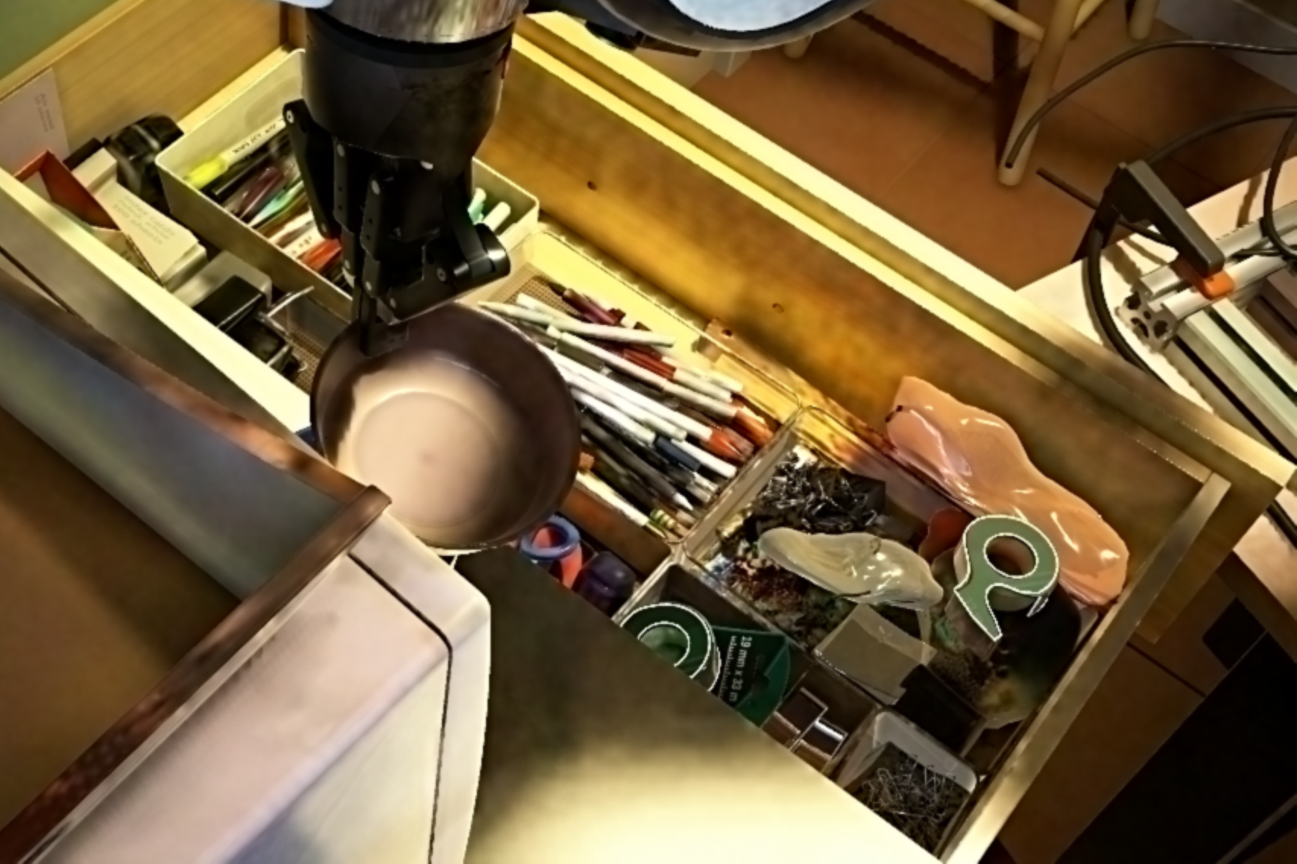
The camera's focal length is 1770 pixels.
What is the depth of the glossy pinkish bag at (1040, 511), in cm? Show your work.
Real size ~ 17.7 cm
Opposite edges: (893, 398), (1125, 576)
Size in the image = sqrt((1125 - 893)**2 + (576 - 398)**2) = 292 px
Distance from the camera = focal length * real size / size in the image = 1770 * 17.7 / 292 = 107.3 cm
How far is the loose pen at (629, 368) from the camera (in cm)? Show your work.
Real size ~ 12.6 cm
Opposite edges: (559, 338), (734, 415)
Size in the image = sqrt((734 - 559)**2 + (415 - 338)**2) = 191 px
Distance from the camera = focal length * real size / size in the image = 1770 * 12.6 / 191 = 116.8 cm
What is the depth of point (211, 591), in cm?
52.4
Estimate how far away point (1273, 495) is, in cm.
103.6
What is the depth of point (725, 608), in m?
1.08
